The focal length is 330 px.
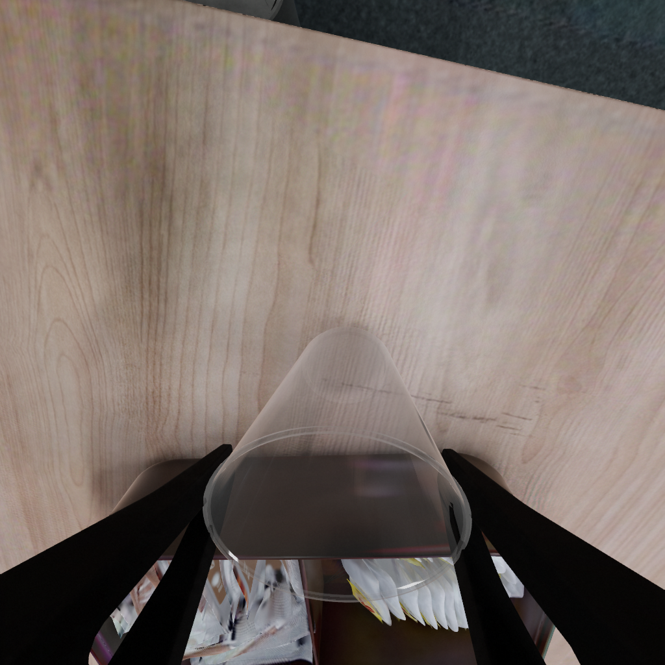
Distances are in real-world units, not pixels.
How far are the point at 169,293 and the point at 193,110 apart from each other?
8.4cm

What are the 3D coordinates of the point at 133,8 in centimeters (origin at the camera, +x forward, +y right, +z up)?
(12.5, -7.6, 12.4)

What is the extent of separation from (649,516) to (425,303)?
224 mm

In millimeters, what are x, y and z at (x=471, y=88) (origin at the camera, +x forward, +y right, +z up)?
(132, 56, 98)

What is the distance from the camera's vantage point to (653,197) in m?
0.14

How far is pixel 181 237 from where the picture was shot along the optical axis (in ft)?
0.52

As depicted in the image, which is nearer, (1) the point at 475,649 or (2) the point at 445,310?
(1) the point at 475,649

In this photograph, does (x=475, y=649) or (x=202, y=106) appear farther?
(x=202, y=106)

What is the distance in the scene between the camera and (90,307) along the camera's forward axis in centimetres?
17.4

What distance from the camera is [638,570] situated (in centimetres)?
24.4

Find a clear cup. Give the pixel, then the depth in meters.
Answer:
(367,510), 0.127 meters

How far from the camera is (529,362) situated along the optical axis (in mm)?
179

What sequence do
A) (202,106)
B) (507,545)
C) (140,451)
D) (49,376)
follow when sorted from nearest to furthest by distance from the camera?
1. (507,545)
2. (202,106)
3. (49,376)
4. (140,451)

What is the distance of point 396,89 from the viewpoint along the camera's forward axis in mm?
133

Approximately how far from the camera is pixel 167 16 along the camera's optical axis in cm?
12.6

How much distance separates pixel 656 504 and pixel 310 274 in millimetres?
272

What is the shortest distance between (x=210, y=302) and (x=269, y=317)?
0.03 m

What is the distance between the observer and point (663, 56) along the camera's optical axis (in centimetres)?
60.6
